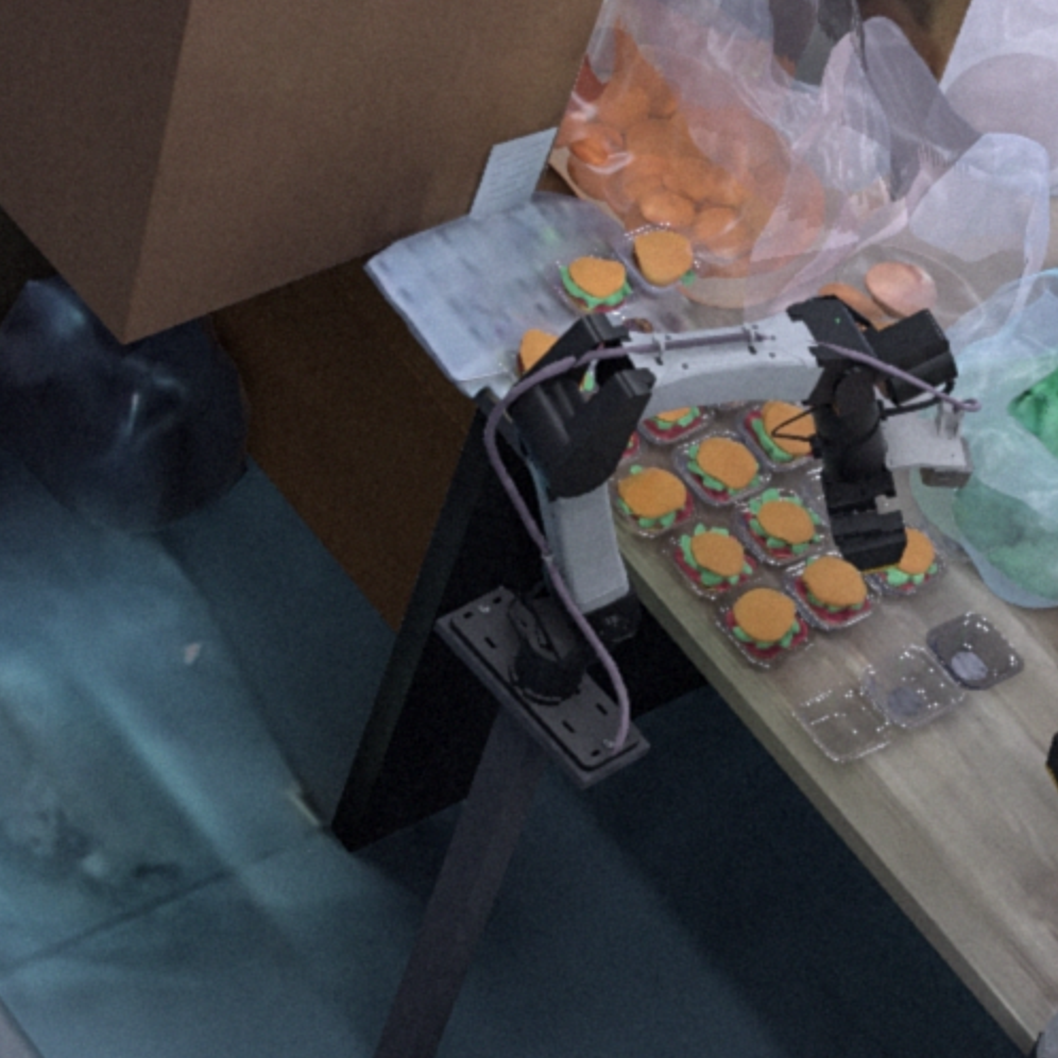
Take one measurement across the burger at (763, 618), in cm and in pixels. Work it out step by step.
Real size ~ 6.5 cm
Opposite edges: (746, 593), (784, 649)
Size in pixels = sqrt((784 - 746)**2 + (649 - 593)**2) = 68 px
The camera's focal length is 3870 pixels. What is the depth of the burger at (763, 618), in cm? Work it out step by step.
Depth = focal length * real size / size in pixels = 3870 * 6.5 / 68 = 369.9 cm
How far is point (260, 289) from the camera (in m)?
3.653
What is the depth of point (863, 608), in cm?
359.5
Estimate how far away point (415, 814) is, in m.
4.236
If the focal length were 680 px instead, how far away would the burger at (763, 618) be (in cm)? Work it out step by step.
Depth = focal length * real size / size in pixels = 680 * 6.5 / 68 = 65.0 cm
